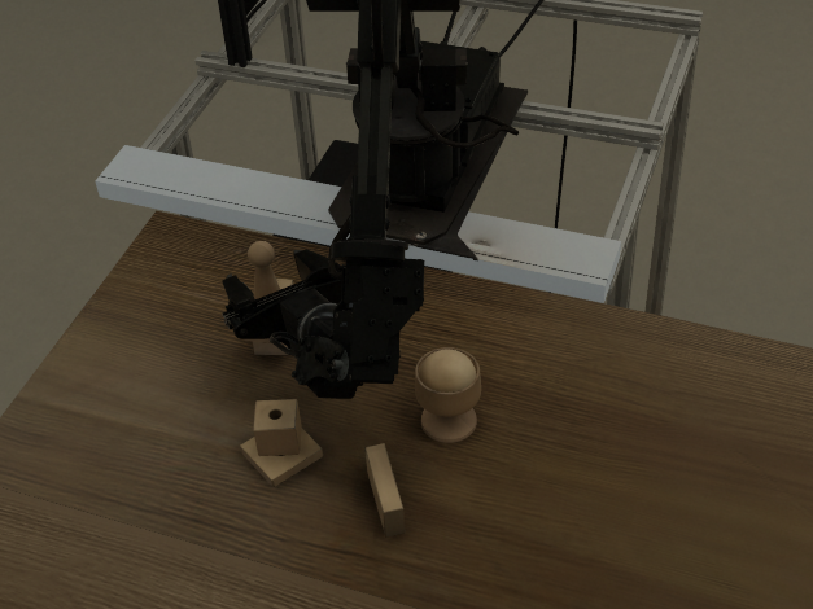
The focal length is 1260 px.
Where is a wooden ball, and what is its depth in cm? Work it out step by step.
Location: (445, 366)
Endpoints: (419, 371), (475, 371)
Apparent size = 475 - 419 = 56 px
True size ≈ 4.1 cm
Distance from the camera = focal length × true size / apparent size = 1260 × 4.1 / 56 = 92.2 cm
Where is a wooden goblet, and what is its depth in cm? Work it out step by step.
Location: (447, 421)
Endpoints: (416, 395), (481, 395)
Apparent size = 481 - 416 = 65 px
True size ≈ 4.7 cm
Distance from the camera = focal length × true size / apparent size = 1260 × 4.7 / 65 = 91.1 cm
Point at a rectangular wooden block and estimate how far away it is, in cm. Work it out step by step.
Location: (387, 508)
Endpoints: (372, 445), (397, 535)
Apparent size = √((397 - 372)² + (535 - 445)²) = 93 px
True size ≈ 6.6 cm
Distance from the camera = focal length × true size / apparent size = 1260 × 6.6 / 93 = 89.4 cm
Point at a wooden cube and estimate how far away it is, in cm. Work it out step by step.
Location: (284, 428)
Endpoints: (277, 400), (277, 456)
Apparent size = 456 - 400 = 56 px
True size ≈ 4.1 cm
Distance from the camera = focal length × true size / apparent size = 1260 × 4.1 / 56 = 92.2 cm
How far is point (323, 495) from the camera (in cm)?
91.1
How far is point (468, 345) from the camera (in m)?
1.01
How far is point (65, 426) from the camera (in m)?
0.98
